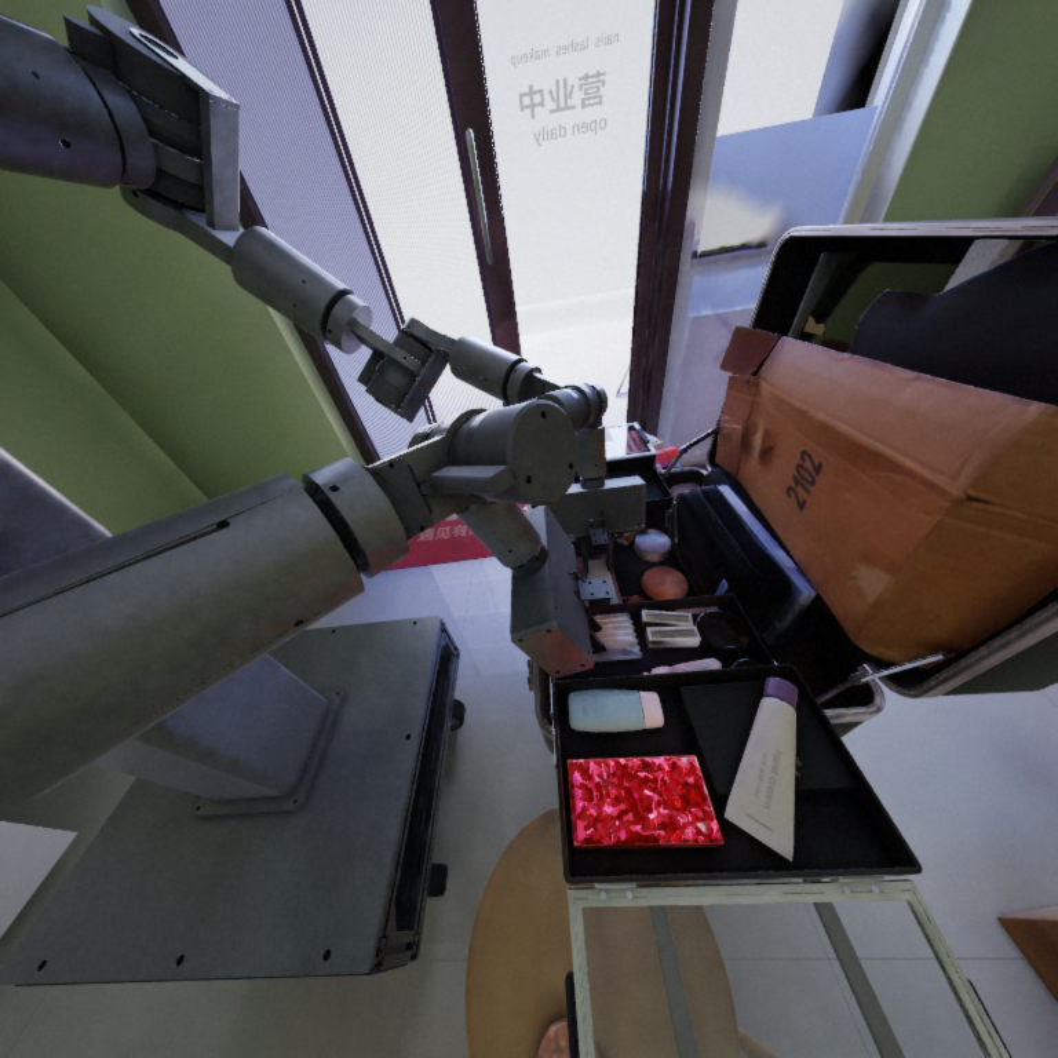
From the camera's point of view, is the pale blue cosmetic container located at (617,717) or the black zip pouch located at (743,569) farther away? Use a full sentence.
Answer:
Ranking the black zip pouch located at (743,569) and the pale blue cosmetic container located at (617,717) by depth, the farther comes out as the black zip pouch.
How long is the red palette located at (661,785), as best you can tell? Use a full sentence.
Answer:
The estimate for the length of the red palette located at (661,785) is 12.1 centimetres.
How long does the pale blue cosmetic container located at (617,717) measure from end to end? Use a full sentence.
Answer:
At full length, the pale blue cosmetic container located at (617,717) measures close to 7.5 centimetres.
